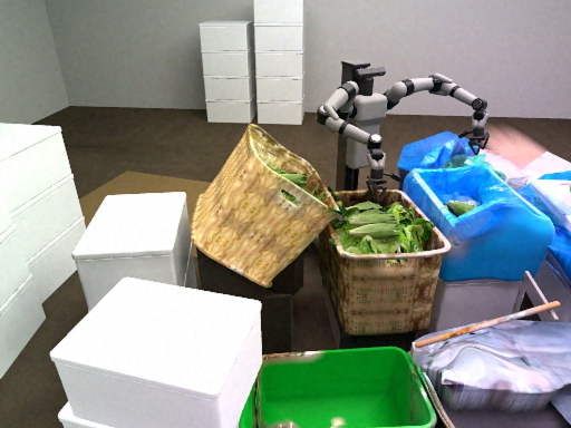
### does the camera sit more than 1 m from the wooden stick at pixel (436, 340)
Yes

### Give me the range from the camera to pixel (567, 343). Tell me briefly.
Its depth is about 1.72 m.

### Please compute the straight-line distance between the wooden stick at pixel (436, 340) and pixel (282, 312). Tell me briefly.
Estimated: 0.67 m.

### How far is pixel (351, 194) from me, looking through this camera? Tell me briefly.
2.37 m.

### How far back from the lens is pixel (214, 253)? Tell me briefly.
Somewhere near 1.80 m.

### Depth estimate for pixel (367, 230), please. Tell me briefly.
Roughly 1.96 m.

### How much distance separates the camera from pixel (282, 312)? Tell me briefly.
Pixel (282, 312) sits about 2.00 m away.

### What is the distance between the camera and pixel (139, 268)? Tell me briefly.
Pixel (139, 268) sits about 1.87 m away.

